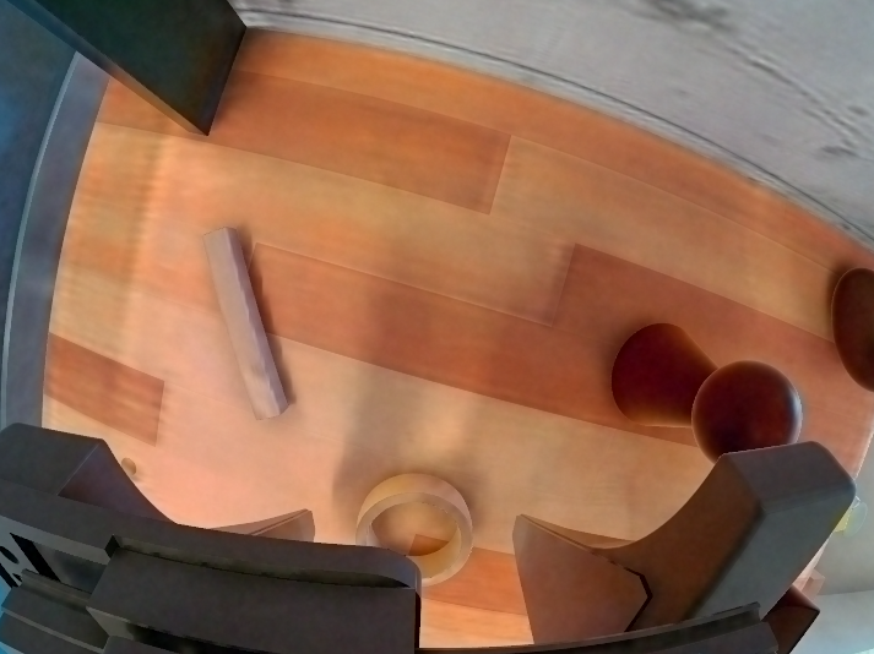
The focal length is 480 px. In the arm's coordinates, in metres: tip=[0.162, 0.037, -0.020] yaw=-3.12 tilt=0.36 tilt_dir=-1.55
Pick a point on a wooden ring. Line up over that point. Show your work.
Wooden ring: pixel (402, 489)
Where the gripper would land: (414, 501)
Offset right in the picture ≈ -0.004 m
Offset up in the picture ≈ 0.012 m
Picture right, in the arm's axes = (cos(yaw), sin(yaw)) = (cos(-3.12), sin(-3.12)) = (-1.000, -0.022)
Picture up, in the arm's axes = (-sin(yaw), cos(yaw)) = (0.022, -1.000)
Move = offset right × picture right + offset up × picture up = -0.004 × (-1.000, -0.022) + 0.012 × (0.022, -1.000) = (0.004, -0.012) m
Target = tip + move = (0.162, 0.037) + (0.004, -0.012) = (0.166, 0.025) m
Distance to move = √(0.004² + (-0.012)²) = 0.013 m
Lined up before the move (within 0.02 m)? 0.013 < 0.02, so yes
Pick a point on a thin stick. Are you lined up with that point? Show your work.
Thin stick: pixel (238, 305)
Where the gripper would land: (414, 501)
Offset right in the picture ≈ -0.059 m
Offset up in the picture ≈ 0.071 m
Picture right, in the arm's axes = (cos(yaw), sin(yaw)) = (cos(-3.12), sin(-3.12)) = (-1.000, -0.022)
Picture up, in the arm's axes = (-sin(yaw), cos(yaw)) = (0.022, -1.000)
Move = offset right × picture right + offset up × picture up = -0.059 × (-1.000, -0.022) + 0.071 × (0.022, -1.000) = (0.061, -0.070) m
Target = tip + move = (0.162, 0.037) + (0.061, -0.070) = (0.223, -0.033) m
Distance to move = √(0.061² + (-0.070)²) = 0.093 m
Lined up (within 0.02 m)? 0.093 ≥ 0.02, so no
